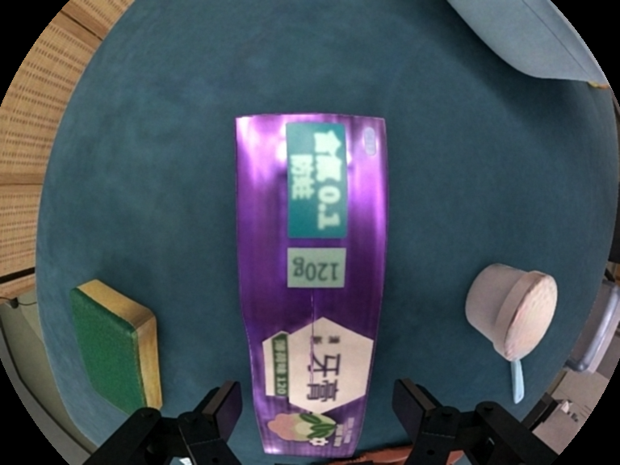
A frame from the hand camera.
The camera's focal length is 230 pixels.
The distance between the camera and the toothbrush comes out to 13.3cm.
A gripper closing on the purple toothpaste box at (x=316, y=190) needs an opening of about 5.3cm.
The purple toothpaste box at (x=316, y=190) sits 7.7cm from the camera.
